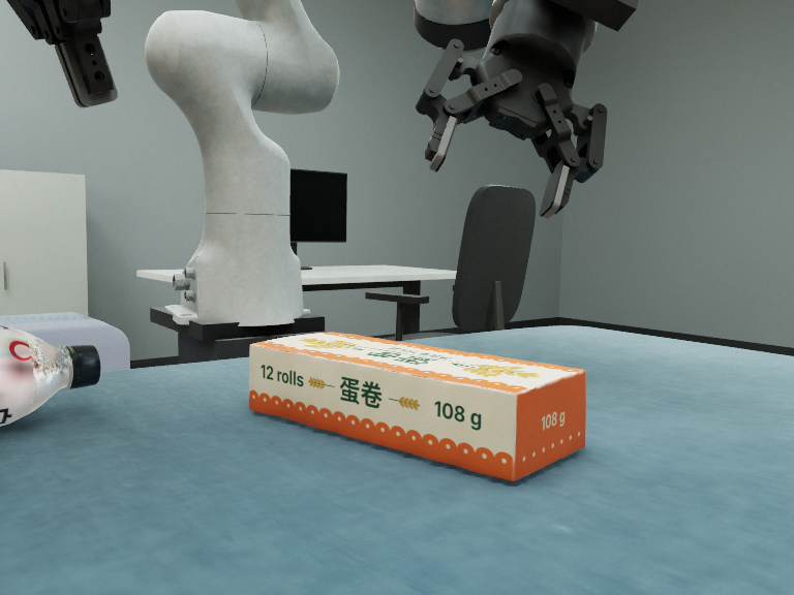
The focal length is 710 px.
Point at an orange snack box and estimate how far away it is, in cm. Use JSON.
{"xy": [424, 401], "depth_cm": 41.2}
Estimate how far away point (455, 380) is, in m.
0.40
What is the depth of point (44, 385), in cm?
46.8
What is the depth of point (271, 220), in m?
0.90
